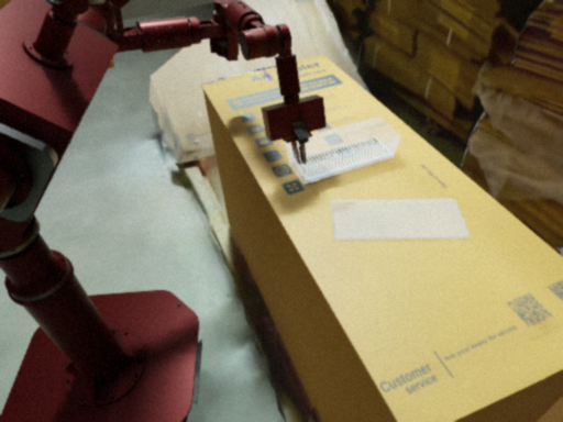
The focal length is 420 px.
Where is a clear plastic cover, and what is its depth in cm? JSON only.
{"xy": [417, 218], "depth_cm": 94.6}
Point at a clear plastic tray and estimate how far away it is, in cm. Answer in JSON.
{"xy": [356, 157], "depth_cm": 105.5}
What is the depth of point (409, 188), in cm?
102.3
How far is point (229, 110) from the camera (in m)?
1.321
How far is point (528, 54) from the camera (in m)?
1.733
